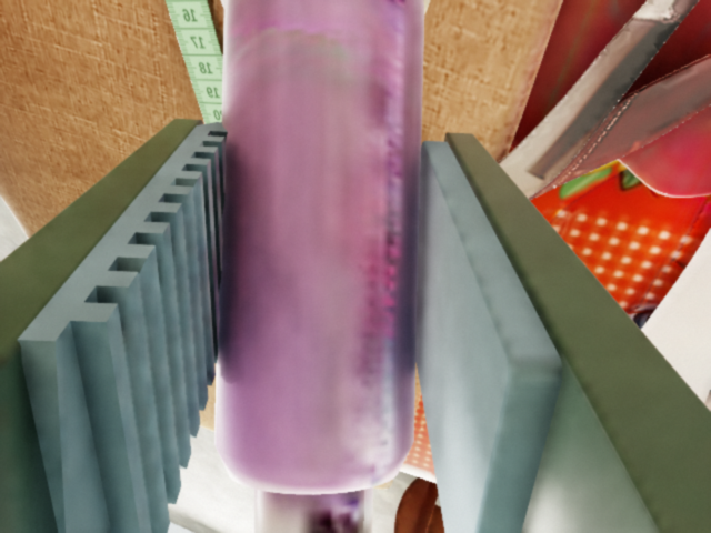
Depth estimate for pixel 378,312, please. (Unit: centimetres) About 6.5 centimetres
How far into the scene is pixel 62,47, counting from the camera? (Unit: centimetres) About 25.6 centimetres
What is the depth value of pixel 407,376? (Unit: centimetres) About 6.8 centimetres
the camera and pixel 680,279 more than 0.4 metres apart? No
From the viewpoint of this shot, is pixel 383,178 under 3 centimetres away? No
